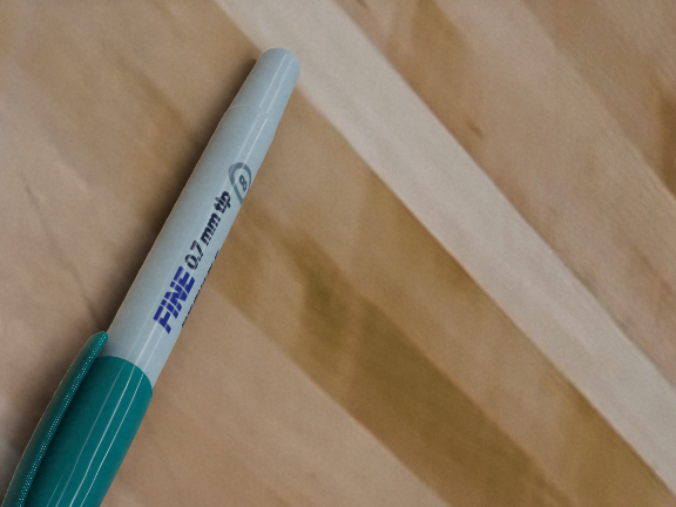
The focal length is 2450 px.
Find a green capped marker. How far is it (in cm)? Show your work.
Position in the image: (241, 153)
Edge pixels: (178, 198), (232, 224)
Span in the image = √((232 − 178)² + (224 − 198)²) = 60 px
Actual span ≈ 1.0 cm
Distance from the camera = focal length × actual span ÷ span in the image = 2450 × 1.0 ÷ 60 = 40.8 cm
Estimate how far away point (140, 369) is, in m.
0.378
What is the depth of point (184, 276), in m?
0.396
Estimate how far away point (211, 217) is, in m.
0.408
